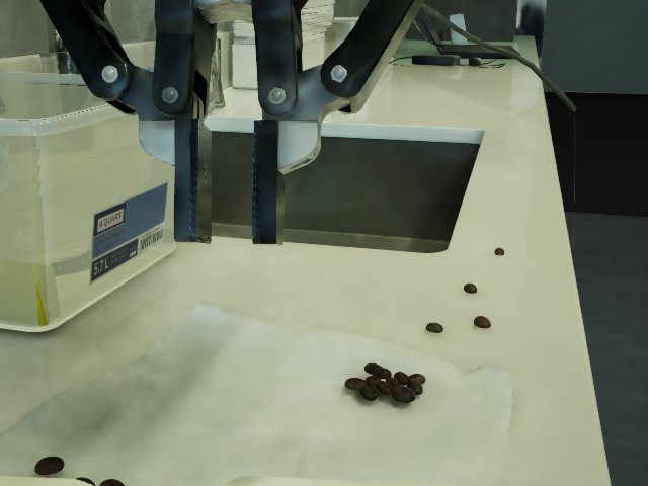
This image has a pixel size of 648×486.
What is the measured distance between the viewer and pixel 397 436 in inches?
12.46

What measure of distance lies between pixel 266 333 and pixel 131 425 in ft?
0.322

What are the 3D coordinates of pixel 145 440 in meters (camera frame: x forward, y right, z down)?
(0.313, -0.071, 0.079)

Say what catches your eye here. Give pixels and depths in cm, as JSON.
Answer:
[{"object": "coffee bean", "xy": [47, 467], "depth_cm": 28.7}, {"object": "black power adapter", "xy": [432, 61], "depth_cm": 199.8}]

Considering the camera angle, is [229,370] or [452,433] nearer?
[452,433]

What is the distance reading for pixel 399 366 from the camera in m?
0.372

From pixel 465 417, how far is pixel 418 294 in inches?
5.80

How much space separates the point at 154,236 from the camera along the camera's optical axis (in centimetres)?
50.0

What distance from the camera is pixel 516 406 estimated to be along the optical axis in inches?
13.49

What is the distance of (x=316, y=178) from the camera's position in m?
1.137

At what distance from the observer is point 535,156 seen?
0.877 meters

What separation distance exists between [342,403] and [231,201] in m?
0.861

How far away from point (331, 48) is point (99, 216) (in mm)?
1451

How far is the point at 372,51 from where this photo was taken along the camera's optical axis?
23.0 centimetres

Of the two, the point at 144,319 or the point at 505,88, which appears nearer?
the point at 144,319

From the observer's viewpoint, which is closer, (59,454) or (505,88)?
(59,454)

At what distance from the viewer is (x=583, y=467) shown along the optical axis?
0.299 m

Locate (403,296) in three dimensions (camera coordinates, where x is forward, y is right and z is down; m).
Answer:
(0.467, 0.047, 0.032)
